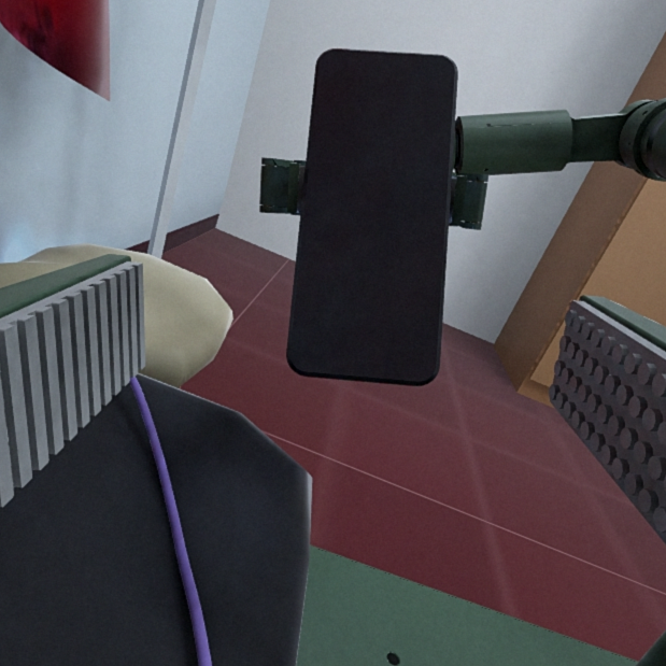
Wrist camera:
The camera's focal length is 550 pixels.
**Question:** From the camera's point of view, is the purple wire hanger at (193,605) more than 20 inches away? Write 1 for yes and 0 for no.
**Answer:** 0

**Question:** What distance separates the spot at (365,328) from the camera, in inches?
**Answer:** About 9.8 inches.

**Question:** For this image, is the camera closer to the phone at (378,182) or not, when compared with the spot at (606,156)? Write 1 for yes and 0 for no.
**Answer:** 1

**Question:** How far from the camera would you say the spot at (121,326) is, in inches?
**Answer:** About 3.9 inches.

